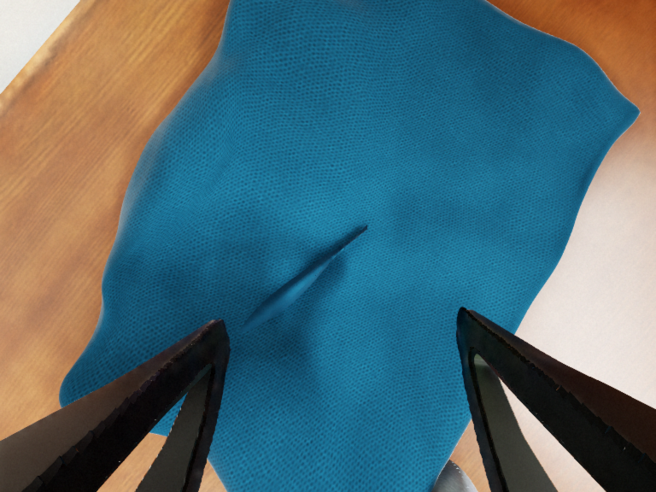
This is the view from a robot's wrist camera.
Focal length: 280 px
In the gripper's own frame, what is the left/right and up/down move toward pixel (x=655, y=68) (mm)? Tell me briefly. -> Shift 178 mm to the right and 89 mm up.
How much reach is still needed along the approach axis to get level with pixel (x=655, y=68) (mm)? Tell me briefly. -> Looks like 107 mm.
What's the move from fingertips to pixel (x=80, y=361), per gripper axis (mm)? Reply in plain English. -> About 114 mm to the left, 32 mm down and 15 mm forward.
